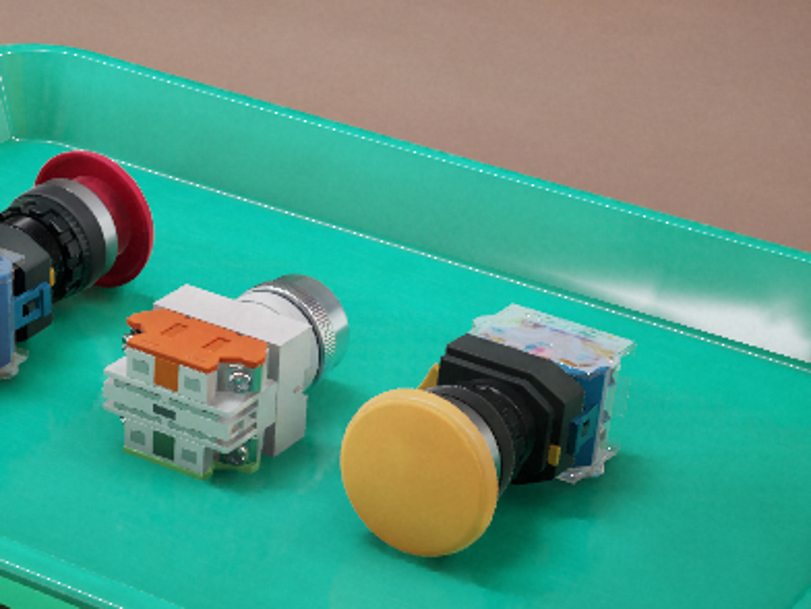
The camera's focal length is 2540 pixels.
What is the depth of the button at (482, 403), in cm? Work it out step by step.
True size ≈ 3.7 cm
Edge pixels: (449, 341), (526, 484)
Size in the image = √((526 − 449)² + (484 − 341)²) = 162 px
Distance from the camera = focal length × true size / size in the image = 2540 × 3.7 / 162 = 58.0 cm
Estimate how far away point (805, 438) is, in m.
0.62
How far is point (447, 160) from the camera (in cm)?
71.1
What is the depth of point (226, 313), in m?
0.60
